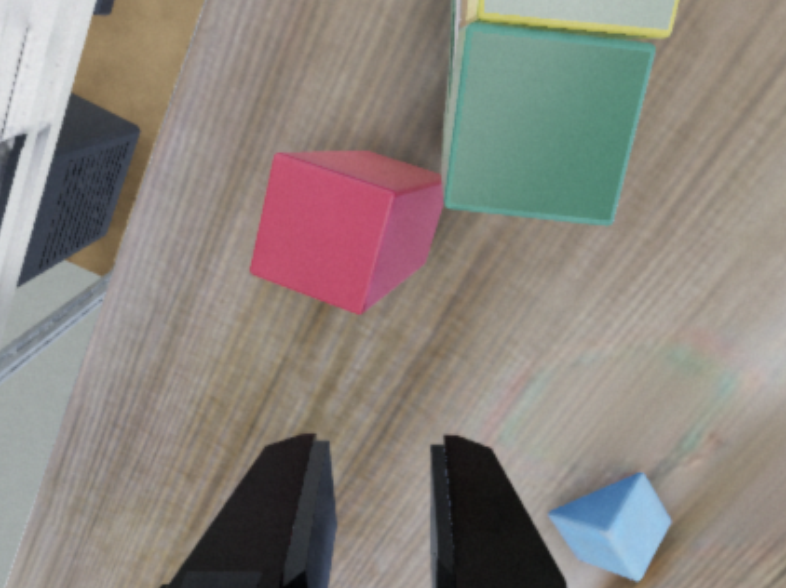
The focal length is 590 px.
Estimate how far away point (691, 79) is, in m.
0.175
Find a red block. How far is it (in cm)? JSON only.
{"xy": [356, 218], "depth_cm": 12.6}
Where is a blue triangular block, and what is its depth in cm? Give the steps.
Position in the image: (628, 536)
Opposite edges: (575, 556), (663, 506)
Apparent size = √((663 − 575)² + (556 − 506)²) = 101 px
Real size ≈ 4.1 cm
Distance from the camera = focal length × real size ÷ apparent size = 590 × 4.1 ÷ 101 = 24.0 cm
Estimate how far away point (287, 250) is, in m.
0.132
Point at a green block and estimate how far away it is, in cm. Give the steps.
Position in the image: (561, 142)
Opposite edges: (447, 113), (634, 135)
Apparent size = √((634 − 447)² + (135 − 113)²) = 188 px
Real size ≈ 3.1 cm
Distance from the camera = focal length × real size ÷ apparent size = 590 × 3.1 ÷ 188 = 9.7 cm
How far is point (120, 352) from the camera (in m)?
0.216
